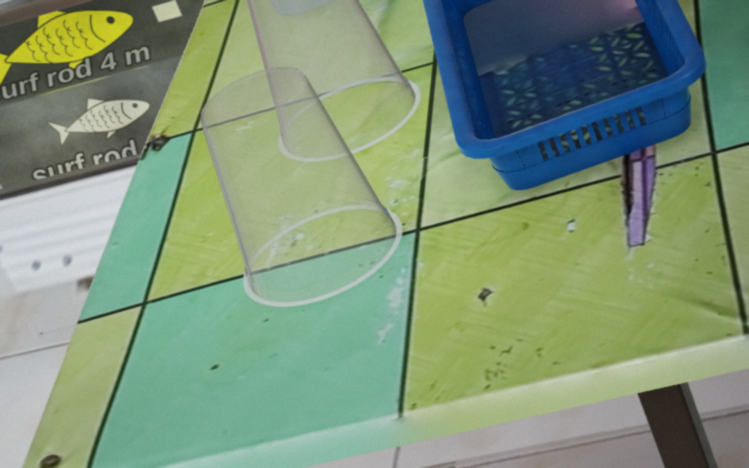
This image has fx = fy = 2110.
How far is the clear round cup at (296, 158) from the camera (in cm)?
129.6
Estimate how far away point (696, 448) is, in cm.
120.1
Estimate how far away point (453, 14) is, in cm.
153.7
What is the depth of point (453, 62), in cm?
141.0
